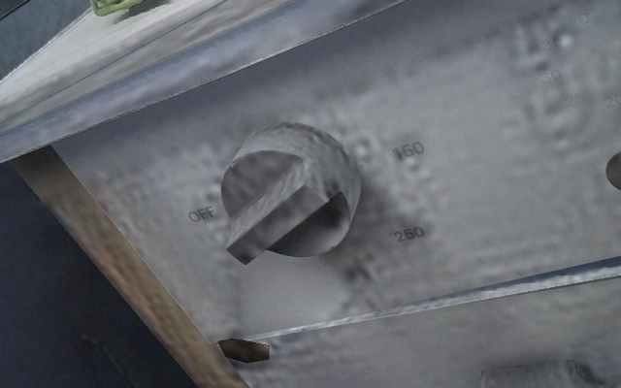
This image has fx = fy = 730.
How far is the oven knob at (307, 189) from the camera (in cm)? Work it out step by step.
True size: about 4.1 cm
Edges: (221, 196), (361, 185)
Apparent size = sqrt((361 - 221)^2 + (196 - 185)^2) = 140 px
Distance = focal length * true size / apparent size = 730 * 4.1 / 140 = 21.4 cm
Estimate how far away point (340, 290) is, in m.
0.245
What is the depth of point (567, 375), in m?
0.225
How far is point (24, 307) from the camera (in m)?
0.374
